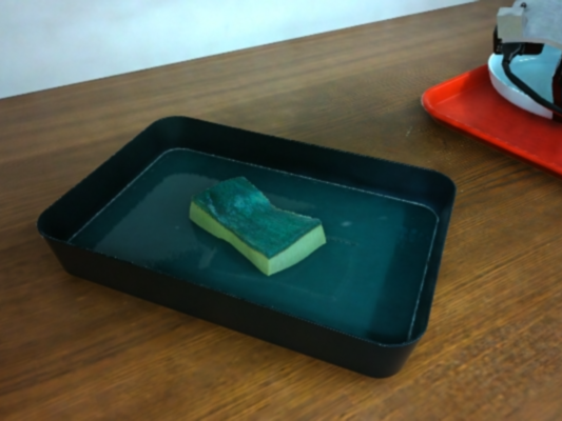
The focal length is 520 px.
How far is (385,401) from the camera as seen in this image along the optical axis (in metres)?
0.300

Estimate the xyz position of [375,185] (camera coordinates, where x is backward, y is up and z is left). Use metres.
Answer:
(-0.435, 0.021, -0.079)

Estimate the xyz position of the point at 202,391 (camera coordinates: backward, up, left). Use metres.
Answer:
(-0.302, -0.106, 0.046)

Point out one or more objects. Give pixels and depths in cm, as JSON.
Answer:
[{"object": "black tray", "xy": [311, 309], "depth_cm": 33.7}, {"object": "green sponge", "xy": [269, 235], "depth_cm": 36.6}]

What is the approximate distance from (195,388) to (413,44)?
0.613 metres

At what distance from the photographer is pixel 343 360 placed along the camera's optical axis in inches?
12.02

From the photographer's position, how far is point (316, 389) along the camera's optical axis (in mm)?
305

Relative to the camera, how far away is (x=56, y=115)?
562 mm

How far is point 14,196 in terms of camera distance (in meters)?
0.446

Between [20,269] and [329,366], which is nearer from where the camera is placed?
[329,366]

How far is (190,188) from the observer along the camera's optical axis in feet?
1.442

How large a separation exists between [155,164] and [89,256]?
151 millimetres

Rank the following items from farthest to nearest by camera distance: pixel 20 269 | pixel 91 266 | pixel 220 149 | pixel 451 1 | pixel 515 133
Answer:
pixel 451 1, pixel 515 133, pixel 220 149, pixel 20 269, pixel 91 266

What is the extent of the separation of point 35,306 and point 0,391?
6.4 cm

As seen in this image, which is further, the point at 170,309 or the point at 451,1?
the point at 451,1

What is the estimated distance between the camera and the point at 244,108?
0.582 m

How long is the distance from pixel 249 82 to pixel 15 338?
0.413 meters

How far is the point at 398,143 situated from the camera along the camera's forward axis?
0.529 m
